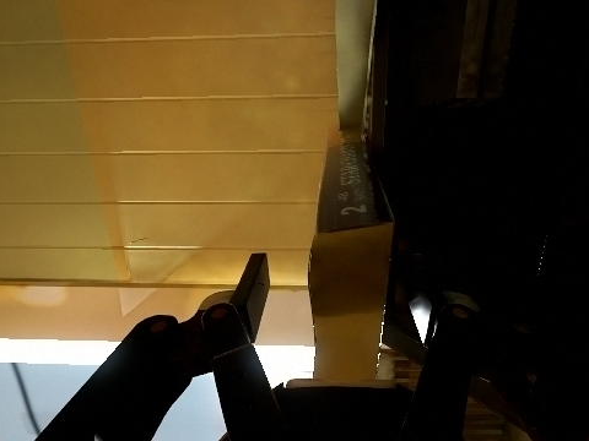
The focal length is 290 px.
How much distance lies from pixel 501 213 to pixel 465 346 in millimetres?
192

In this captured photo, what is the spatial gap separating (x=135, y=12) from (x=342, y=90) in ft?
1.40

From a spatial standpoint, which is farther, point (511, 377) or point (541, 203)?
point (541, 203)

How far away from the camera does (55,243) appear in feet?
1.93

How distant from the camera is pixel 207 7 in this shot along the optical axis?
43.3cm

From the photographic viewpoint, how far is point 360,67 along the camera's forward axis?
0.18 metres

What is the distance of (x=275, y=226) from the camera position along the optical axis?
50.5cm

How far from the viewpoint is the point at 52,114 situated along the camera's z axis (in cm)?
52.1

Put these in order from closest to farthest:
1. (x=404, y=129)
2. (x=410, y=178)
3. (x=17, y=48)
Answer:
1. (x=404, y=129)
2. (x=410, y=178)
3. (x=17, y=48)

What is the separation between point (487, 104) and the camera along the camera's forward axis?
0.802ft

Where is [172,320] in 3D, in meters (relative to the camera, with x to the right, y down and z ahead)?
(-0.040, 0.033, 0.102)

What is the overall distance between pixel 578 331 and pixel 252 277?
8.06 inches

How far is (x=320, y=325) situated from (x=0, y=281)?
2.520ft

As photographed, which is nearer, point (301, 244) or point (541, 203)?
point (541, 203)

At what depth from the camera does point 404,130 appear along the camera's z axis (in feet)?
0.54

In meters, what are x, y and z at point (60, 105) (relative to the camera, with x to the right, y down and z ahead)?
(-0.368, -0.185, 0.514)

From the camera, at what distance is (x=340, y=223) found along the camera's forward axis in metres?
0.10

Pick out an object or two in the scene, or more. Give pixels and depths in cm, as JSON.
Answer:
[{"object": "thick book", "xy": [346, 343], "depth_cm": 12.6}]
